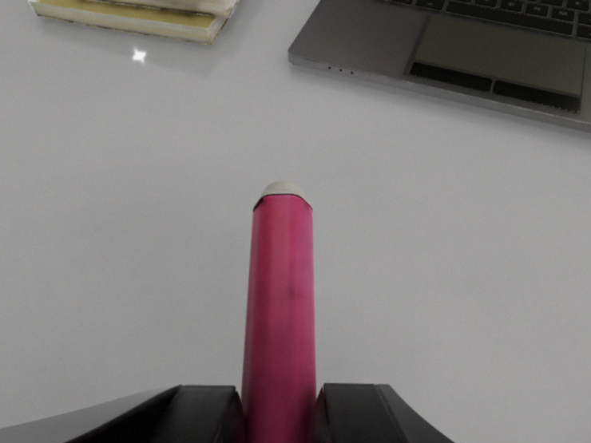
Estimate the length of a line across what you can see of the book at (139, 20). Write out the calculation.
Physical size ≈ 15.3 cm
Endpoints: (31, 7), (220, 31)
Apparent size = √((220 − 31)² + (31 − 7)²) = 191 px
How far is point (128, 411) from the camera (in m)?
0.053
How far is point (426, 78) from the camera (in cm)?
28.5
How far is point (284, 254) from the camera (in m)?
0.092
